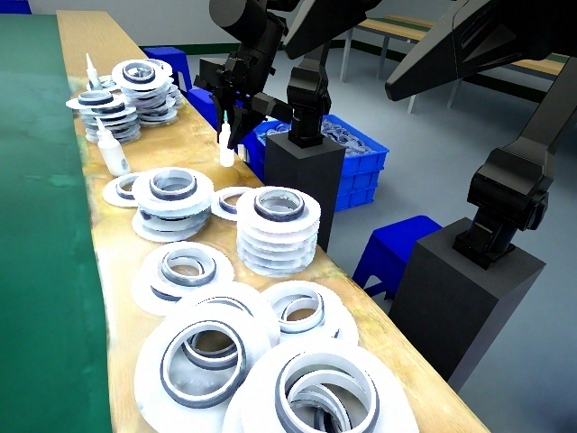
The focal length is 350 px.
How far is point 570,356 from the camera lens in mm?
1162

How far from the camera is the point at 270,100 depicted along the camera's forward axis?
0.499m

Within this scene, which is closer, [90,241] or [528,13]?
[528,13]

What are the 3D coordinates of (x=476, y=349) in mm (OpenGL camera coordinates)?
(313, -222, -581)

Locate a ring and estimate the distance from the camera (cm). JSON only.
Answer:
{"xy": [157, 277], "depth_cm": 41.7}

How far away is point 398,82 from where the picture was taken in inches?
6.42

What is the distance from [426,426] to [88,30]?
218.7cm

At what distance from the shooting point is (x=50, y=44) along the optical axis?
1.572 m

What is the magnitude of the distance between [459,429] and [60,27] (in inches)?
90.30

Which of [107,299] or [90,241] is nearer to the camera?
[107,299]

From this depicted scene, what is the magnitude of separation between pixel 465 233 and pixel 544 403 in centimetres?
85.5

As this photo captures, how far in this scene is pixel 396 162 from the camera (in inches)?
89.81

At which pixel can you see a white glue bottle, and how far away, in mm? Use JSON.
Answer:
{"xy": [227, 158], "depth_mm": 594}

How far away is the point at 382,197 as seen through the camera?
191.2 cm

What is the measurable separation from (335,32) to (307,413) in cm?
29.1

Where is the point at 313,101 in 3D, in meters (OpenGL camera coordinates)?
(0.052, 0.242, -0.732)

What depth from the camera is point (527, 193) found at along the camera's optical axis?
41.8 cm

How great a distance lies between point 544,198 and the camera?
0.433m

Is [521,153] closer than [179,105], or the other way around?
[521,153]
